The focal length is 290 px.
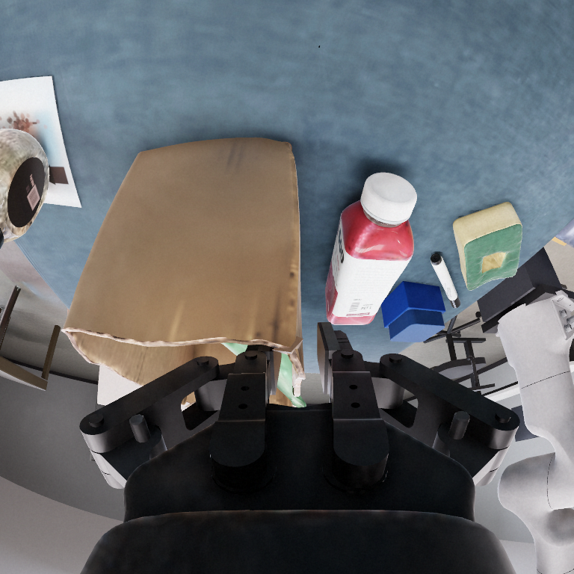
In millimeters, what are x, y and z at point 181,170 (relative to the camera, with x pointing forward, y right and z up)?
(177, -70, 77)

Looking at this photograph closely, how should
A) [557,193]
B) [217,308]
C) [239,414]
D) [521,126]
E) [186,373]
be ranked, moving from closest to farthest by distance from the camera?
1. [239,414]
2. [186,373]
3. [217,308]
4. [521,126]
5. [557,193]

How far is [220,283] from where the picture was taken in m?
0.130

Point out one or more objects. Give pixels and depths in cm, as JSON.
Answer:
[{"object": "cardboard box", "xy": [139, 289], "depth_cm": 12.5}, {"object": "blue block", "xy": [418, 318], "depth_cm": 34.0}]

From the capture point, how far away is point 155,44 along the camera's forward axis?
126 mm

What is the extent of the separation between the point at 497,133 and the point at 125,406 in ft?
0.943

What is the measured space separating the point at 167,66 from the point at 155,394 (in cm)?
18.9

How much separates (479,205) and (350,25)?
0.209m

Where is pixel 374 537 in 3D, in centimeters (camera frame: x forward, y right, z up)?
(2.0, 0.8, -2.4)

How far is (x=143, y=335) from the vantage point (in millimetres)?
112

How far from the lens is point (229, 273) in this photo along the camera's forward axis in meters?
0.134

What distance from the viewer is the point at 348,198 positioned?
0.813 ft

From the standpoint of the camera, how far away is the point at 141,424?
7.1cm

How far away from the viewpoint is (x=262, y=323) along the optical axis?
12.1 cm

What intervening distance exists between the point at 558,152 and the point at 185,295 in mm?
325

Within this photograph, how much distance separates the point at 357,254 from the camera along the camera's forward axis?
22.5cm

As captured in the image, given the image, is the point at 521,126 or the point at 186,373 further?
the point at 521,126

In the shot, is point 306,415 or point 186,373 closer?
point 306,415
